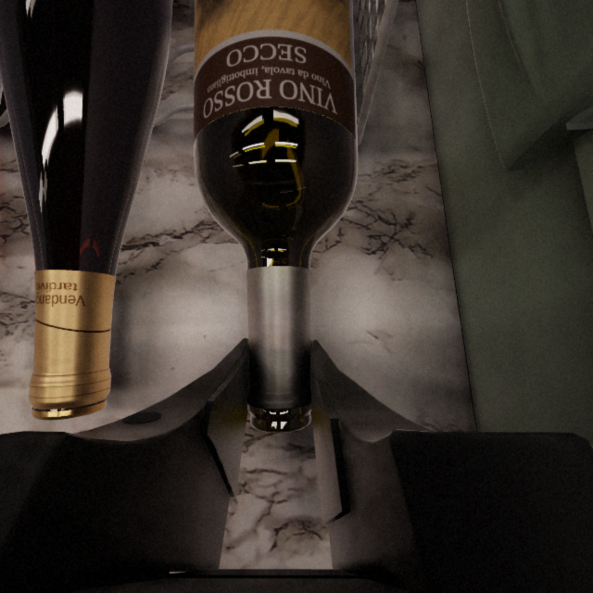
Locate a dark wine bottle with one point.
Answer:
(295, 141)

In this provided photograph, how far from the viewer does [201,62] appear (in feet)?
0.404

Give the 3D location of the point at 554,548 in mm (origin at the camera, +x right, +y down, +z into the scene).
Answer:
(22, 22, 27)

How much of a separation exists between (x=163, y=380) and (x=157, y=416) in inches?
4.28

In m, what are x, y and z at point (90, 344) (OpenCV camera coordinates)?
(-0.091, 0.021, 0.136)

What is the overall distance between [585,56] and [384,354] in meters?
0.135

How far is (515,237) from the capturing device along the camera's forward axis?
115 mm

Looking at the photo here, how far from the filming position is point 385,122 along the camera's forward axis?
193 mm

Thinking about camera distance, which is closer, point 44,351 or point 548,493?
point 548,493

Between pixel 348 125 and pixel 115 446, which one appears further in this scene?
pixel 348 125

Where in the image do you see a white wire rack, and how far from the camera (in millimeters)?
(384, 29), 117 millimeters

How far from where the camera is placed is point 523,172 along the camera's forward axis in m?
0.108

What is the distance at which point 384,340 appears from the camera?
17.2 centimetres

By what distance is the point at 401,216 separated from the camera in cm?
18.4

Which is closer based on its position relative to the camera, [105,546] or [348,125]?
[105,546]

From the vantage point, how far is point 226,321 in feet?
0.571

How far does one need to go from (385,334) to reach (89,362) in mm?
146

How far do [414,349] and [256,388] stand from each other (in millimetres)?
93

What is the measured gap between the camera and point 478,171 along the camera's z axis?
13.7 cm
